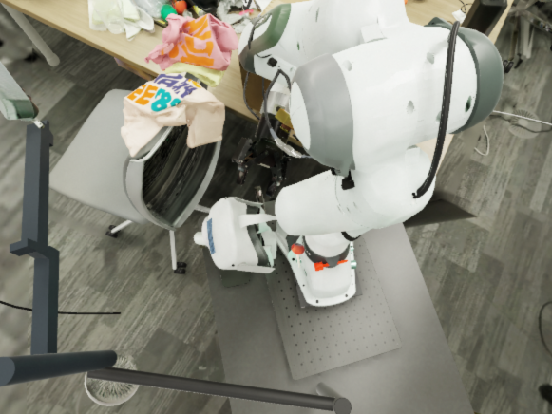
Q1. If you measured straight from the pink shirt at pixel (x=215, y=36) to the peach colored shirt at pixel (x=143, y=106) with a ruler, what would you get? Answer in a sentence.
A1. That's roughly 24.3 cm.

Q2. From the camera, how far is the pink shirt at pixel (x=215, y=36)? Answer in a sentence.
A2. I'd say 88.5 cm.

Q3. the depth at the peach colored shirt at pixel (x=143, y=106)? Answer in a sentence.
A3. It's 83.0 cm away.

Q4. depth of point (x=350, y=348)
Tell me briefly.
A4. Around 91.6 cm.

